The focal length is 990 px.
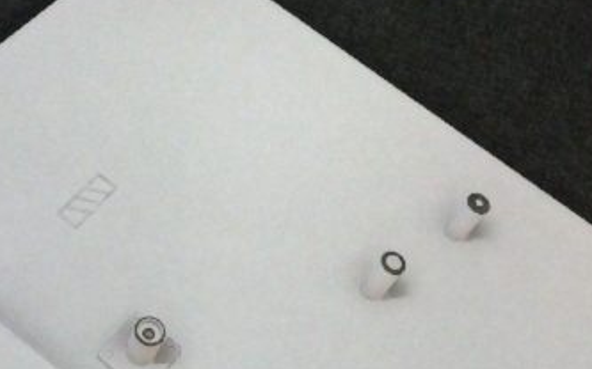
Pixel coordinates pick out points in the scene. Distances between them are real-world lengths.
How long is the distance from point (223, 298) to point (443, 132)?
10.8 cm

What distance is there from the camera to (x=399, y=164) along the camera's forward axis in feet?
1.110

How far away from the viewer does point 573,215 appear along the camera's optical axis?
1.147 ft

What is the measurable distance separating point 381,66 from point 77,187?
13.0cm

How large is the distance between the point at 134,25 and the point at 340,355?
13.2 centimetres

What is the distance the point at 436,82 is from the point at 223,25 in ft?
0.277

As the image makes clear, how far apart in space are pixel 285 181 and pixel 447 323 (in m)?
0.067

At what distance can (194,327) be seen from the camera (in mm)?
284

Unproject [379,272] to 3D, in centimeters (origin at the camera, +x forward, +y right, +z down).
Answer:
(29.5, 2.4, 2.6)

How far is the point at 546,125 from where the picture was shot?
37.9 centimetres

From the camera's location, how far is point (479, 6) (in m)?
0.402

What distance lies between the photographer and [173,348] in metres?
0.278

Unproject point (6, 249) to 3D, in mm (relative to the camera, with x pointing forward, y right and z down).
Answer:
(279, -83, 19)

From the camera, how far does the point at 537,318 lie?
322 mm

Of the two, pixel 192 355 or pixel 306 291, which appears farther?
pixel 306 291

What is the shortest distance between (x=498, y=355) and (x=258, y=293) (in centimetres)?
7.7

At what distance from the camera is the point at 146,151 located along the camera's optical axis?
310 millimetres

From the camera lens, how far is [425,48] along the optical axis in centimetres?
38.1

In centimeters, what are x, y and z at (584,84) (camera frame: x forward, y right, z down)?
(39.6, 11.2, -4.0)
